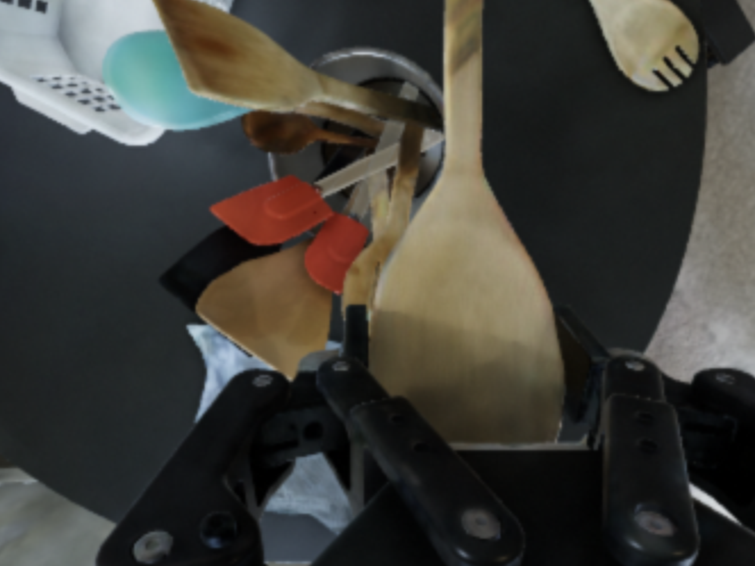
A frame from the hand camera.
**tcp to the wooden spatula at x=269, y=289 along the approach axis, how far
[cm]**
18.0 cm.

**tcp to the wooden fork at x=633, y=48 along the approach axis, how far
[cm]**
37.5 cm.

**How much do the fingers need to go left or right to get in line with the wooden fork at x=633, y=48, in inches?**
Right: 8.3 in.

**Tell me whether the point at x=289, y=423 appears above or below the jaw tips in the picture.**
Below.

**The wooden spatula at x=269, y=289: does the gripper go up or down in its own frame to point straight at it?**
Down.

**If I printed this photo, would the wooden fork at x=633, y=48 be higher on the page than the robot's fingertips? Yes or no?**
Yes.

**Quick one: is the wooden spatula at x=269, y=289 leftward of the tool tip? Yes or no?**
Yes.

